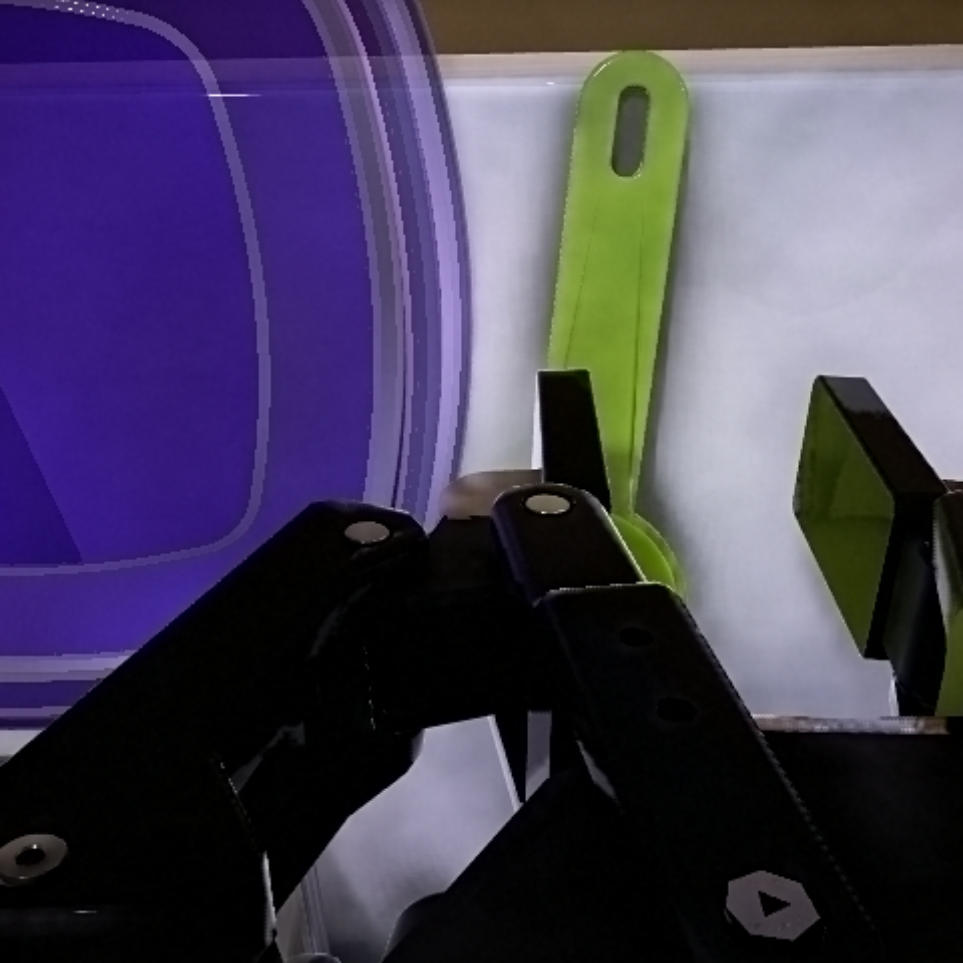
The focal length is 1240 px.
Are my fingertips within 9.9 cm of the green measuring spoon @ (628, 277)? Reply YES or NO.
=> YES
Are my fingertips within 10 cm of the surface at (737, 5)? Reply YES or NO.
=> NO
Are my fingertips within 20 cm of the surface at (400, 877)? Reply YES or NO.
=> YES
Are my fingertips within 11 cm of the surface at (596, 85)? Reply YES or NO.
=> YES
